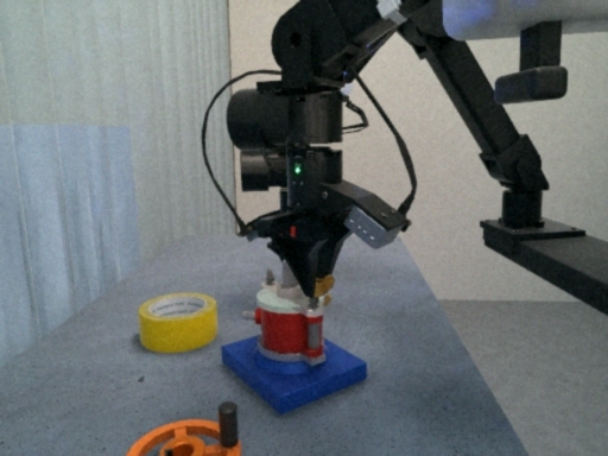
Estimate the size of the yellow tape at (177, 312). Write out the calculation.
Actual size ≈ 10.4 cm
Opposite edges: (139, 323), (217, 323)
Size in pixels = 217 - 139 = 78 px
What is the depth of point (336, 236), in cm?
50.0
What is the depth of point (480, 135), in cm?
74.3
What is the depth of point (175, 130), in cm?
130.4
